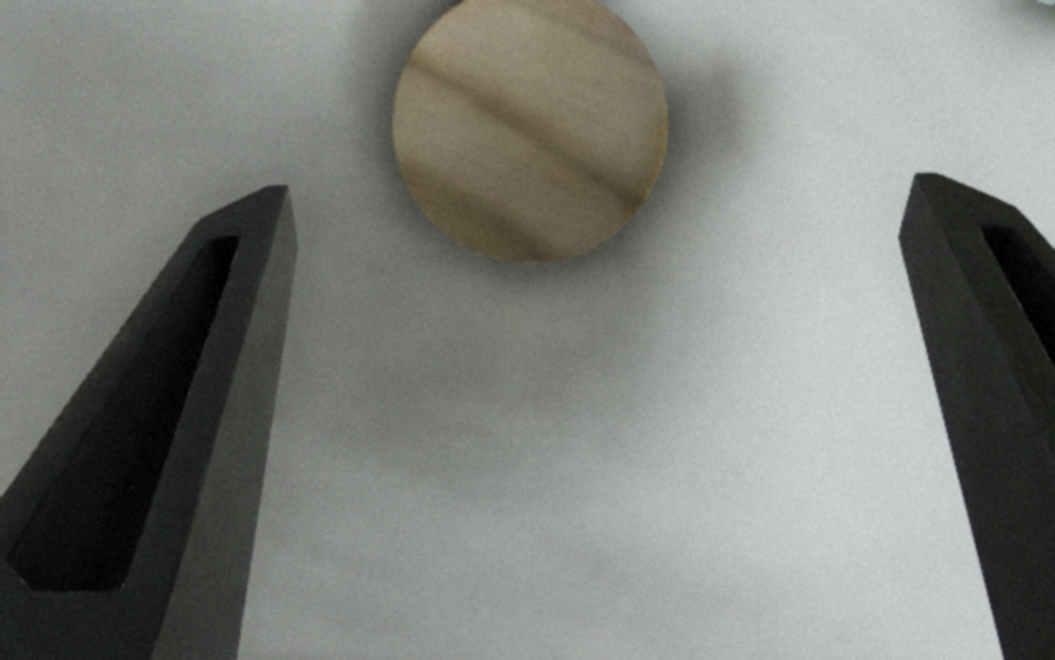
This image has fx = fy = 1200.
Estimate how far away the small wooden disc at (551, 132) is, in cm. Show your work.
Real span ≈ 3.1 cm
Edge pixels: (392, 132), (667, 132)
Span in pixels = 667 - 392 = 275 px
Depth = focal length * real span / span in pixels = 1200 * 3.1 / 275 = 13.5 cm
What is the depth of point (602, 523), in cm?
16.9
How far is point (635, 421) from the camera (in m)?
0.166
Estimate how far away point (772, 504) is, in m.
0.169
